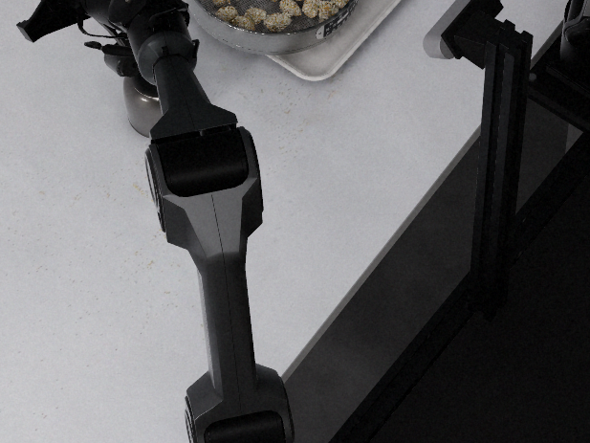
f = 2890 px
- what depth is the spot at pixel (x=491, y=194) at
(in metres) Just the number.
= 2.80
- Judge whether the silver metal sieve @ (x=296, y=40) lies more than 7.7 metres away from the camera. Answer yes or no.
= No
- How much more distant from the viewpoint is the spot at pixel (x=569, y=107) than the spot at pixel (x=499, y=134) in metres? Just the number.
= 0.40
